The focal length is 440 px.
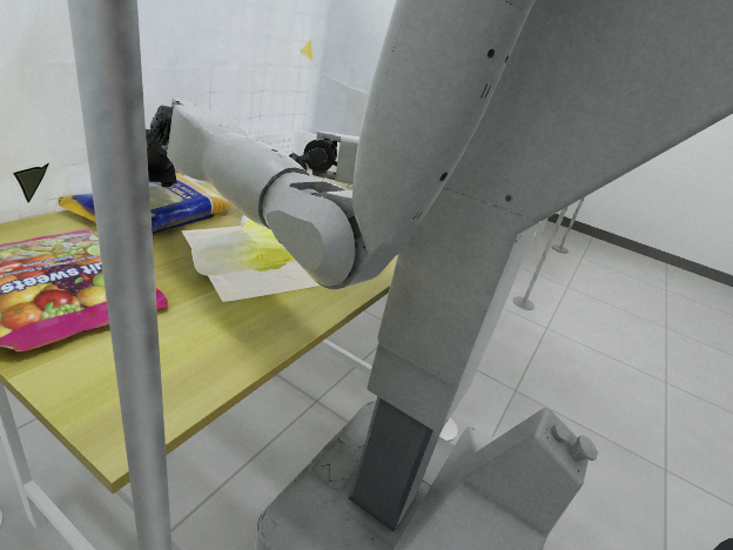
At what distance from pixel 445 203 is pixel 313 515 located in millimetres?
744

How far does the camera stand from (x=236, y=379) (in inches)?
22.53

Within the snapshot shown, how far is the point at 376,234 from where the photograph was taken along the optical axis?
1.527 feet

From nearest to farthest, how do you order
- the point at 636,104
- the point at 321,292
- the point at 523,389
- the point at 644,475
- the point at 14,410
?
the point at 636,104 → the point at 321,292 → the point at 14,410 → the point at 644,475 → the point at 523,389

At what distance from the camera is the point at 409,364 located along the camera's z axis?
0.743 meters

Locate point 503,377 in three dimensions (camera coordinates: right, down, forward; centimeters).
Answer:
(57.8, 43.4, 184.5)

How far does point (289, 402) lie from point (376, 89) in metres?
1.299

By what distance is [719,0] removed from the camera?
393 millimetres

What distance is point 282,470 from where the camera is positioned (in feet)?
4.232

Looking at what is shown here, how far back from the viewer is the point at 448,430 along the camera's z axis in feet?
5.004

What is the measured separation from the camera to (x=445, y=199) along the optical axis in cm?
59.7

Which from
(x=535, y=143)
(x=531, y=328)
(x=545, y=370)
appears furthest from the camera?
(x=531, y=328)

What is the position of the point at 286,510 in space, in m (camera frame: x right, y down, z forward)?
(-0.174, 0.509, 0.948)

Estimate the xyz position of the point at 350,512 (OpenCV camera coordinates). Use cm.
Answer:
(-3.5, 52.8, 97.2)

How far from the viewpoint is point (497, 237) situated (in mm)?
576

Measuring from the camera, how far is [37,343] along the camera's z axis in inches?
21.35

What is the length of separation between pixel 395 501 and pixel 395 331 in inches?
16.74

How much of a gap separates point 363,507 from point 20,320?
2.504 ft

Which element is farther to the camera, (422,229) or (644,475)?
(644,475)

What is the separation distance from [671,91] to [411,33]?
0.273 metres

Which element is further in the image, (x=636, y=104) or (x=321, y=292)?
(x=321, y=292)

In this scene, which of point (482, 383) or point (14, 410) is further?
point (482, 383)

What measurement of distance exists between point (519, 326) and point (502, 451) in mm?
1563
